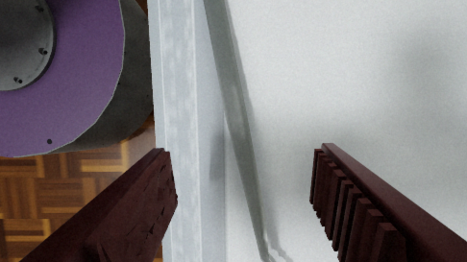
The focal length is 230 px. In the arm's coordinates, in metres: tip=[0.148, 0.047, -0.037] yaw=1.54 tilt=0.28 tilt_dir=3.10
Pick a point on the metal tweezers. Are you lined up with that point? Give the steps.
Metal tweezers: at (247, 175)
Where the gripper would land: (243, 168)
Error right in the image ≈ 0.001 m
Error up in the image ≈ -0.003 m
Image right, in the arm's axes = (cos(yaw), sin(yaw)) = (cos(1.54), sin(1.54)) = (0.031, 1.000)
Image up, in the arm's axes = (-sin(yaw), cos(yaw)) = (-1.000, 0.031)
Move = error right × image right + error up × image up = 0.001 × (0.031, 1.000) + (-0.003) × (-1.000, 0.031) = (0.003, 0.001) m
Goal = tip + move = (0.148, 0.047) + (0.003, 0.001) = (0.151, 0.048) m
Distance to move = √(0.003² + 0.001²) = 0.003 m
Lined up (within 0.02 m)? 0.003 < 0.02, so yes
